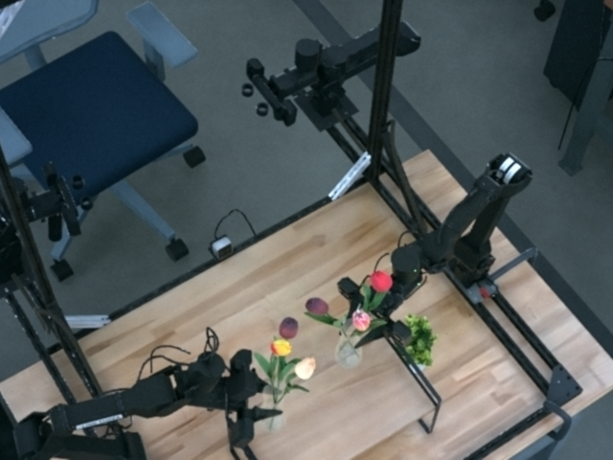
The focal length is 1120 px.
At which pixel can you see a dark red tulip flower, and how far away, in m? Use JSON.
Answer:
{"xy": [312, 304], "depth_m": 2.091}

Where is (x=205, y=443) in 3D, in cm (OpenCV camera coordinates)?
(-22.1, 46.6, 244.6)

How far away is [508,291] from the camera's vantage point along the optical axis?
8.728 feet

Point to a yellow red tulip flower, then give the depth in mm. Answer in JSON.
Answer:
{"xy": [282, 350], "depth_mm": 2032}

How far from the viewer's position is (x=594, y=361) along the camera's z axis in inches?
101.11

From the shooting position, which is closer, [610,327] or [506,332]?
[506,332]

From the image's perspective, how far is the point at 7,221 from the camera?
8.096 feet

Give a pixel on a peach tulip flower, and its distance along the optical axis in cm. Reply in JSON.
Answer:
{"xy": [303, 369], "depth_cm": 201.9}

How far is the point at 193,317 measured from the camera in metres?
2.607

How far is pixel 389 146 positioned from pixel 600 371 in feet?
2.320

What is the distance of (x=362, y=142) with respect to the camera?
2877 millimetres

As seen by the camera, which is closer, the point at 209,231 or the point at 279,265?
the point at 279,265

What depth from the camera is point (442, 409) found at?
2.498 meters

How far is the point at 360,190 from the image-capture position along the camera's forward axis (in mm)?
2805

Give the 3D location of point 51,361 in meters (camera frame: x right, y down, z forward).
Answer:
(-0.574, 0.296, 2.519)

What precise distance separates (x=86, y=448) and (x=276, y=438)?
38.7cm

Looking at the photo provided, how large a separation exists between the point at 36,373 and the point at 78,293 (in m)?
1.037

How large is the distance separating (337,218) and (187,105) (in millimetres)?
1356

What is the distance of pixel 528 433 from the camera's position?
97.35 inches

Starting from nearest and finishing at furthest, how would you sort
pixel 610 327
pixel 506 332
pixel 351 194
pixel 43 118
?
pixel 506 332
pixel 351 194
pixel 43 118
pixel 610 327
